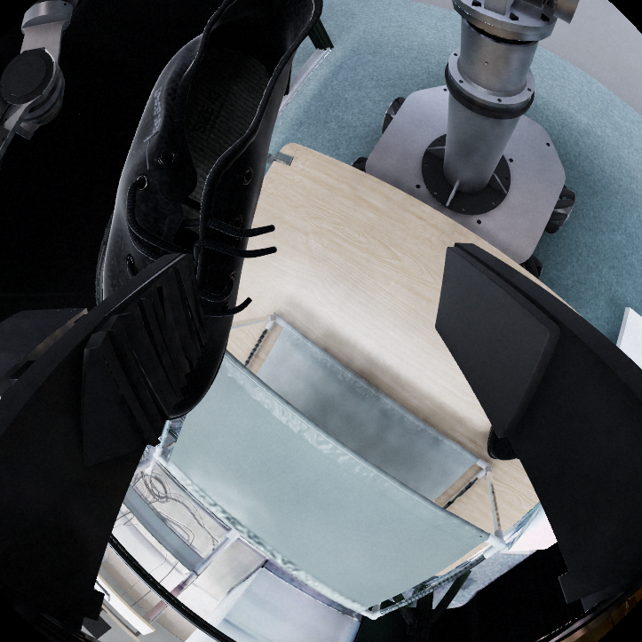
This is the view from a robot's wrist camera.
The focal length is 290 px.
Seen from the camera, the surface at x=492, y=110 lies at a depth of two hundred ninety-one millimetres.
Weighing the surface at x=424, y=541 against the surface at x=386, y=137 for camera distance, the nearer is the surface at x=424, y=541.
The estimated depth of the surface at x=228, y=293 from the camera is one hundred thirty-six millimetres.
